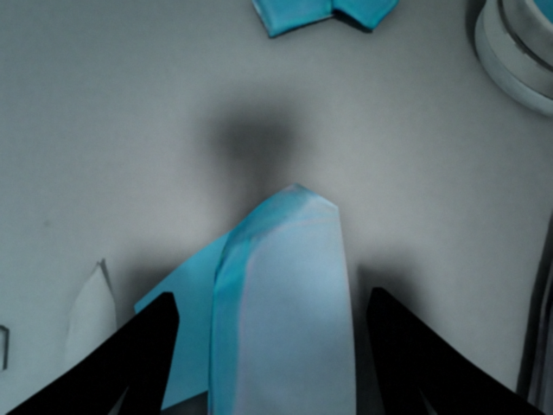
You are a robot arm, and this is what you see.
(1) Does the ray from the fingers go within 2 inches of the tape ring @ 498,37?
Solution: no
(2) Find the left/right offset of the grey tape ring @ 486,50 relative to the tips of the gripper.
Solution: right by 3.5 inches
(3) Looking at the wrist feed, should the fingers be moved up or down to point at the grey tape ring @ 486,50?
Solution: up
